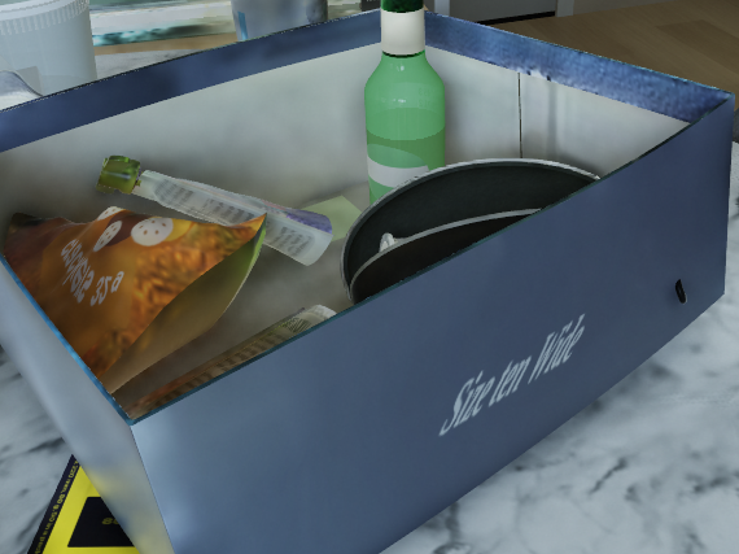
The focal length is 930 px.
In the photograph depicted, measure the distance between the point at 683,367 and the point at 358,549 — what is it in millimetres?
204

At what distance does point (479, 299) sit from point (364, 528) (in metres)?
0.103

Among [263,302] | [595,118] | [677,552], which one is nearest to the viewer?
[677,552]

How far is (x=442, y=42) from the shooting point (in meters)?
0.590

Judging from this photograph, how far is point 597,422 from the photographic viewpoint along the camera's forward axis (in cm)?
44.6

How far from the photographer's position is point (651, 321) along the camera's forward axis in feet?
1.461

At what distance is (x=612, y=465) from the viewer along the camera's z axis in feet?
1.384

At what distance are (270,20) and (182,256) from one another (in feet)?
1.128

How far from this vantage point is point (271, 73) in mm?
587

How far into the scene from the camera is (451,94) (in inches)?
23.74

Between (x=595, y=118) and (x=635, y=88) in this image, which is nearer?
(x=635, y=88)

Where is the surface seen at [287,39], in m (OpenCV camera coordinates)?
(-0.052, -0.149, 0.584)

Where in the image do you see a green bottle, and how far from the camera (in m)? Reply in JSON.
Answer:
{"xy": [412, 94], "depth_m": 0.532}

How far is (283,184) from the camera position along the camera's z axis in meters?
0.618

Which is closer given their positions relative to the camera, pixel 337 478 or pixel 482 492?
pixel 337 478

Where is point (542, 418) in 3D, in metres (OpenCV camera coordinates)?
(0.079, 0.064, 0.422)

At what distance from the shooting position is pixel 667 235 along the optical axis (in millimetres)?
422

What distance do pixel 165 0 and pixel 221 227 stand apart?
625 mm
